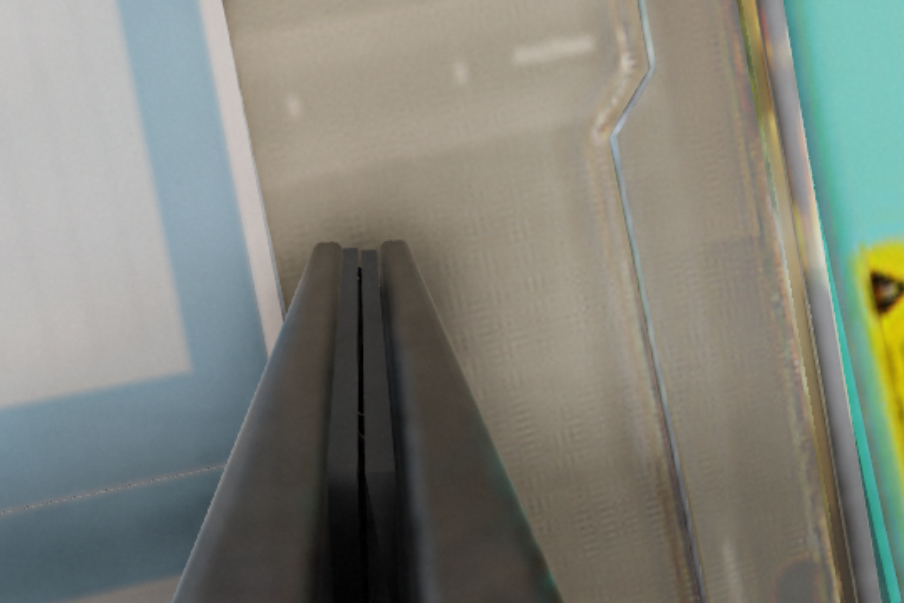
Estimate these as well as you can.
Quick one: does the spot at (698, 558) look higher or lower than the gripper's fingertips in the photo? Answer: lower
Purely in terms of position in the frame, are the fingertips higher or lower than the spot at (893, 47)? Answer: lower
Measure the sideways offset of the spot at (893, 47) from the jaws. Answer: right 85 millimeters
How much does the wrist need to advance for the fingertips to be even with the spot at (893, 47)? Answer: 24 millimeters
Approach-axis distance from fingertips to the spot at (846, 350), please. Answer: 10 millimeters
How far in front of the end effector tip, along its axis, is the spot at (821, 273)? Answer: 6 millimeters
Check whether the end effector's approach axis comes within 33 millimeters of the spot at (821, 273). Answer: nope
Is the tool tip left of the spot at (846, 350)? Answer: yep
